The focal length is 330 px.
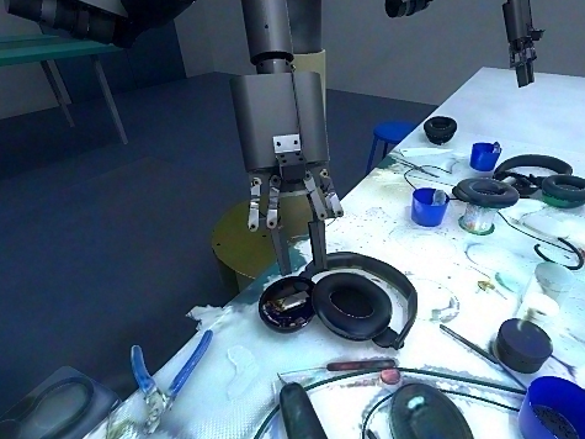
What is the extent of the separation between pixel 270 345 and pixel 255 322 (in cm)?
4.2

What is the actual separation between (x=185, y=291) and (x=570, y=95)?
1.85m

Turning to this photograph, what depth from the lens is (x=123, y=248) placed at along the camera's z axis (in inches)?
71.73

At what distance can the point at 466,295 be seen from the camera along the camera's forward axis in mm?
438

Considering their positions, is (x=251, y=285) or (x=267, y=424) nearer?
(x=267, y=424)

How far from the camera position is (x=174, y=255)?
68.66 inches

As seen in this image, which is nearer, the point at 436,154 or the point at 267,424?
the point at 267,424

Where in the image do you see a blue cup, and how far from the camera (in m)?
(559, 408), 0.297 m

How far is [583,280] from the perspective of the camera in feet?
1.45

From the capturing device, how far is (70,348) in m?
1.33

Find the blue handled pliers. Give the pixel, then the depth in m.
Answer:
(144, 379), 0.369 m

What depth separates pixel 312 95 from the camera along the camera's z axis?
35.6 centimetres

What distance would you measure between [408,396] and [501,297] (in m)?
0.22

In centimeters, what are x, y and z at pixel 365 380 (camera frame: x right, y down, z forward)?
(8.3, 17.9, 35.2)

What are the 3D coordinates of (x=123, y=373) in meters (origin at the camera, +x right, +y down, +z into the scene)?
(-0.566, 0.540, 1.221)

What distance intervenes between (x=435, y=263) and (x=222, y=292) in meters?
1.16

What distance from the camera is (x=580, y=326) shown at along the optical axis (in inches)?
14.94

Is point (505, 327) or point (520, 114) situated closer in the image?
point (505, 327)

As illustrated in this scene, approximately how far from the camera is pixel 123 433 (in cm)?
33.5
